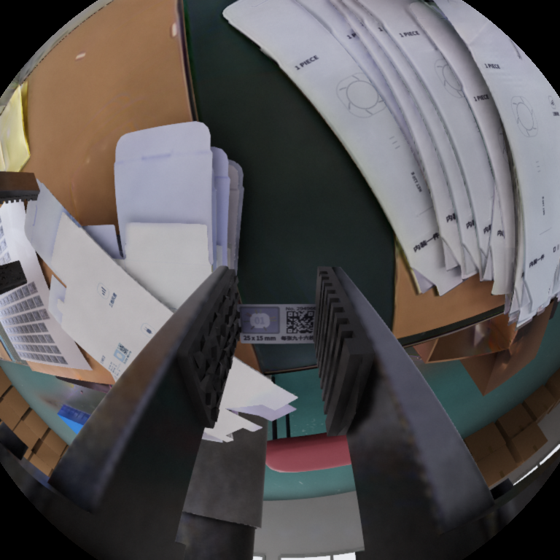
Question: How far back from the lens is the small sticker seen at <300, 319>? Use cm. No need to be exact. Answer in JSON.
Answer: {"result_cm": 7}

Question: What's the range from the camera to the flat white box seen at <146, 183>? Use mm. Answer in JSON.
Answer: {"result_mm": 99}

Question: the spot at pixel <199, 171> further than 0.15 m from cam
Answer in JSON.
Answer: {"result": false}

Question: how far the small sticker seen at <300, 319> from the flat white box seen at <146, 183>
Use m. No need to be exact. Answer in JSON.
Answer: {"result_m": 0.10}

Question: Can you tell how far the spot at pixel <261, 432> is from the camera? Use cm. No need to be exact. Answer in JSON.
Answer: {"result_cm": 37}

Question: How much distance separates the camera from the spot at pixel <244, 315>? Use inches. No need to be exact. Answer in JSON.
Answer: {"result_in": 3}

